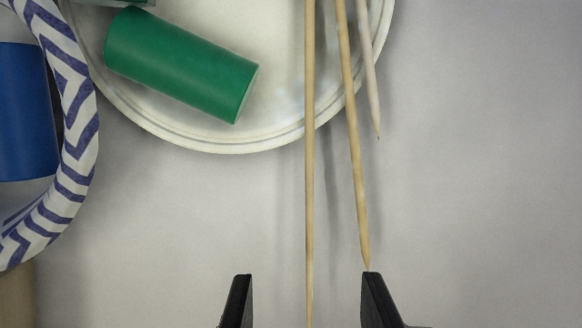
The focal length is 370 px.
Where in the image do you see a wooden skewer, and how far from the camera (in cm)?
(348, 79), 15.9 cm

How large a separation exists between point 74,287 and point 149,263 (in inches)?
1.79

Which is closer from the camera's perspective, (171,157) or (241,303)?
(241,303)

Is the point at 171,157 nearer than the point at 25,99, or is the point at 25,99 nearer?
the point at 25,99

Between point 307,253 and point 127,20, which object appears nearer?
point 127,20

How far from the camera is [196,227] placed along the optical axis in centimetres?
19.4

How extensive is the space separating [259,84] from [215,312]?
128mm

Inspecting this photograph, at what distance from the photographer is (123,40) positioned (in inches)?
5.61

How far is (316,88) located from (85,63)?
0.097m

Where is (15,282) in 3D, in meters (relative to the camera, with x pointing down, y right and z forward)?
(0.060, -0.140, 0.187)

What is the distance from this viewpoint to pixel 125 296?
203 mm

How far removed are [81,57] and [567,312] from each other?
0.893 ft

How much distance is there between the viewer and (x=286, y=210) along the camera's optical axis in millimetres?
192

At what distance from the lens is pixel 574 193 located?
0.188 m

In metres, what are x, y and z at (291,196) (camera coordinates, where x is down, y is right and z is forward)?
(0.017, 0.000, 0.190)

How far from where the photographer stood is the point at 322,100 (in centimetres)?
16.7

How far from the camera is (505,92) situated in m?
0.178

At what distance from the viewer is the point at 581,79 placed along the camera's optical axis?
17.6 cm
